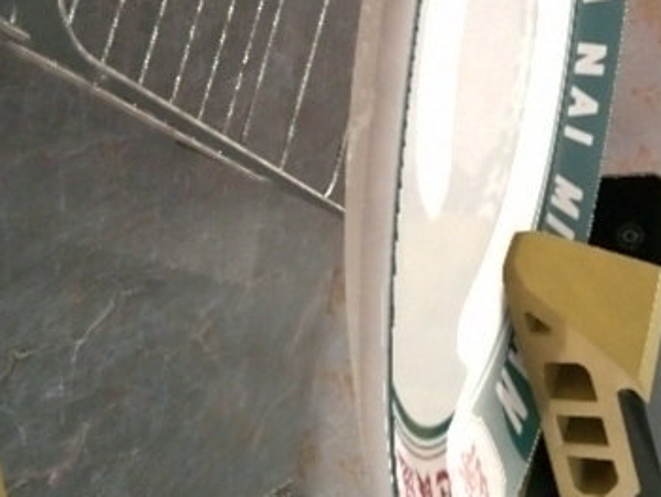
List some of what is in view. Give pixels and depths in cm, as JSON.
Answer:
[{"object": "green rimmed white plate", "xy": [514, 135], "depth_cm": 20.9}]

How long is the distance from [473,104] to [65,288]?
344 mm

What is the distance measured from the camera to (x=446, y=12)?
143 mm

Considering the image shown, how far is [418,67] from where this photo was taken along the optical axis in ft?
0.45

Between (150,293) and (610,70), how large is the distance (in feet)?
1.15

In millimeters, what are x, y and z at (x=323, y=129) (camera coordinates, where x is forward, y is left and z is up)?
(722, 5, 88)

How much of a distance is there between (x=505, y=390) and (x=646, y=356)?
0.03m

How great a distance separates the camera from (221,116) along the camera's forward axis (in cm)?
57.5

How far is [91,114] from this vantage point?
1.510 feet

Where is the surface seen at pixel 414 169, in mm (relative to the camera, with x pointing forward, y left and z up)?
(144, -12, 12)

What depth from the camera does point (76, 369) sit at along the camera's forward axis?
19.69 inches

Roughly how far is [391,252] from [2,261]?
0.37m

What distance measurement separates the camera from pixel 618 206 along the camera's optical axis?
0.30 m

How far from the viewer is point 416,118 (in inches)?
5.51

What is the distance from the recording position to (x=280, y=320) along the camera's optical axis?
72.6cm
